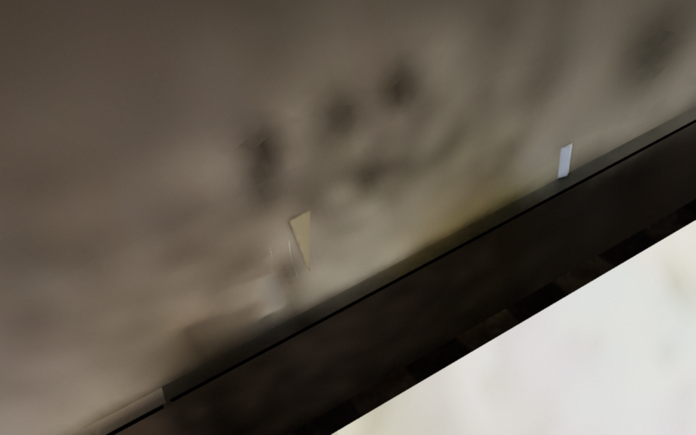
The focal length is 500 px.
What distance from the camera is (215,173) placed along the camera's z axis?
1.352 meters

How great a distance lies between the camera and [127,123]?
117.5 cm

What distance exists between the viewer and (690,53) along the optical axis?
78.45 inches

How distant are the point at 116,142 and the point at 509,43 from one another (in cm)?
116.7

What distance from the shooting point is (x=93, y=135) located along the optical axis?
45.55 inches

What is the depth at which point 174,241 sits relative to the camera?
4.644 feet

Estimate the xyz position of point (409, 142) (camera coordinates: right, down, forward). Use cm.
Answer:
(19.5, -24.0, 159.6)

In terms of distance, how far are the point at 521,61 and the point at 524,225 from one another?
31.06 inches

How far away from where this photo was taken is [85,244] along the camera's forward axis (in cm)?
130.0

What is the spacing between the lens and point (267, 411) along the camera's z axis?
2079 mm

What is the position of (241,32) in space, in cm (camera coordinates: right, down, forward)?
(-25.0, -43.4, 117.4)

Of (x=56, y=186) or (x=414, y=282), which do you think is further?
(x=414, y=282)

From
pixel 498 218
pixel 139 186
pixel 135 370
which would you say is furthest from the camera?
pixel 498 218

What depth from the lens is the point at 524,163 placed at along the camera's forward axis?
1917 millimetres

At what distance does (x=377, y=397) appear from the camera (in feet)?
7.502

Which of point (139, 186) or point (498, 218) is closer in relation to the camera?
point (139, 186)

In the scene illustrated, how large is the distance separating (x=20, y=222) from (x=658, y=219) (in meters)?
2.867

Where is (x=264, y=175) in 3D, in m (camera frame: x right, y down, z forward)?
(-0.237, -0.120, 1.424)

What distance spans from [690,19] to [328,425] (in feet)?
7.184

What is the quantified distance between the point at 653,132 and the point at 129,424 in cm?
234.3

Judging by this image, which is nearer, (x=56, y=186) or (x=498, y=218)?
(x=56, y=186)

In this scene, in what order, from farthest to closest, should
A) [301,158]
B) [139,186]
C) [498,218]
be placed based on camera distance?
[498,218]
[301,158]
[139,186]

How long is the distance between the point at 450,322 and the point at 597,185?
899 millimetres
